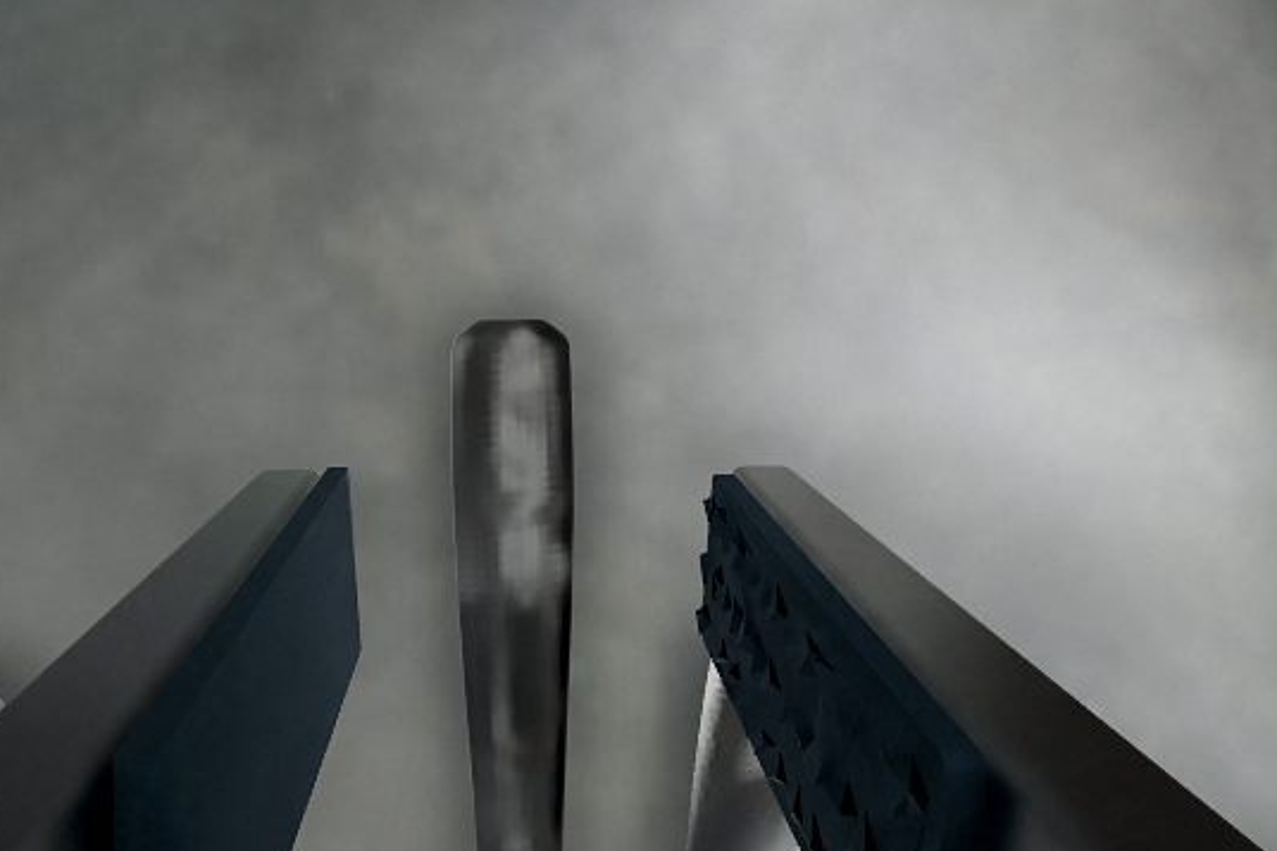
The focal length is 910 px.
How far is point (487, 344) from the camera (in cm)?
11.6
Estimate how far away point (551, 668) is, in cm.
12.7
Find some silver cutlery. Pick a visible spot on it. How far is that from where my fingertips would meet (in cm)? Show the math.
Where the fingertips would meet: pixel (527, 559), depth ≈ 9.4 cm
Silver cutlery: pixel (491, 377), depth ≈ 11.7 cm
Forward = object depth - fingertip depth = 11.7 - 9.4 = 2.3 cm
Right of the fingertips ≈ -0.5 cm
Down from the fingertips ≈ -2.3 cm
Total distance = sqrt(forward^2 + right^2 + down^2) = sqrt(2.3^2 + (-0.5)^2 + (-2.3)^2) = 3.3 cm
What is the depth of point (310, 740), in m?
0.07
